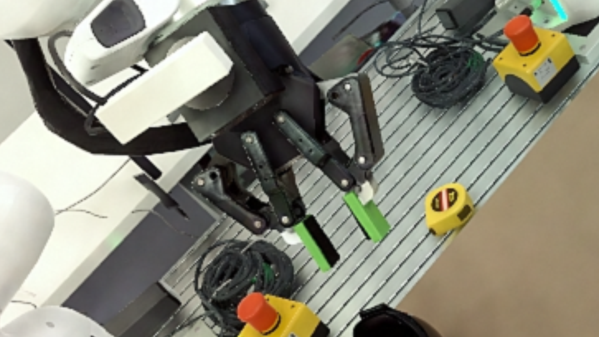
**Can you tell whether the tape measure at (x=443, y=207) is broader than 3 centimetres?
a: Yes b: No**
a

